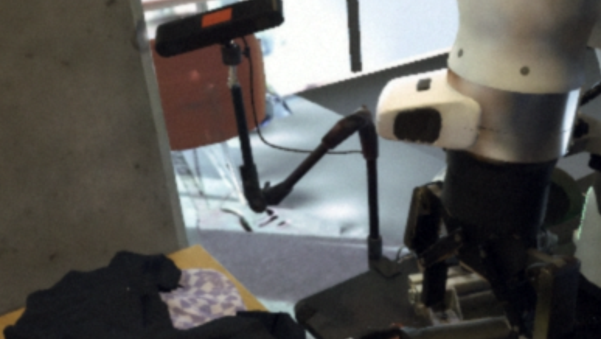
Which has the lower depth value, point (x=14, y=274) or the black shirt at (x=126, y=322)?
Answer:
The black shirt at (x=126, y=322).
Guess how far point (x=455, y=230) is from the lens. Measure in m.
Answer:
0.494 metres.
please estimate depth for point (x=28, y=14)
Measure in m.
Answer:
0.882 metres.
